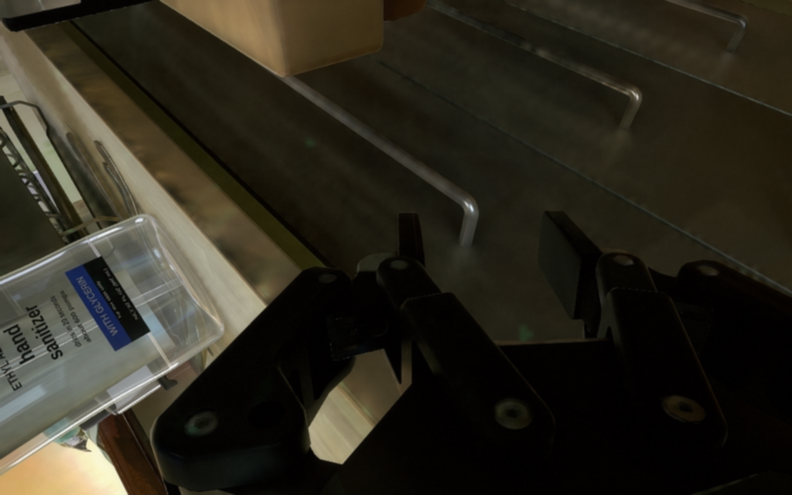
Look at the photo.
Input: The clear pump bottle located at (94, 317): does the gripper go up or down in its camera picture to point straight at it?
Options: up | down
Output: down
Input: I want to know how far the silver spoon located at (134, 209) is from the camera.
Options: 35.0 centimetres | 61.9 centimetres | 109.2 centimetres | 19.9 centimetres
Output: 35.0 centimetres
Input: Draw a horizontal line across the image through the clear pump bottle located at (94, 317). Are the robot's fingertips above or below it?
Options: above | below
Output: above
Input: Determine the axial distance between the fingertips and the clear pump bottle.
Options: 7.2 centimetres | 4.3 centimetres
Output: 7.2 centimetres
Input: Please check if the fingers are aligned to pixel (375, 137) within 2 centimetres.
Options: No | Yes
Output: No
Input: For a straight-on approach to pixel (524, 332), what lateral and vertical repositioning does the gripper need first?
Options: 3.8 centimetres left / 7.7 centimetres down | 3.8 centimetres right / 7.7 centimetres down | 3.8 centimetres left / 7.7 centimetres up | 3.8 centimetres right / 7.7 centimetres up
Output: 3.8 centimetres right / 7.7 centimetres down
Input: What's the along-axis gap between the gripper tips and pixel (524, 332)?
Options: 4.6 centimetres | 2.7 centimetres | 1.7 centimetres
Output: 4.6 centimetres
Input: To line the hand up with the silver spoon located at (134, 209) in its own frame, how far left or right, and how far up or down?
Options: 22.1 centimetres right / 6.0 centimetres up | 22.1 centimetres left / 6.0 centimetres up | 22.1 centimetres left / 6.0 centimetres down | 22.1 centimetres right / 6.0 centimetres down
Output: 22.1 centimetres left / 6.0 centimetres down
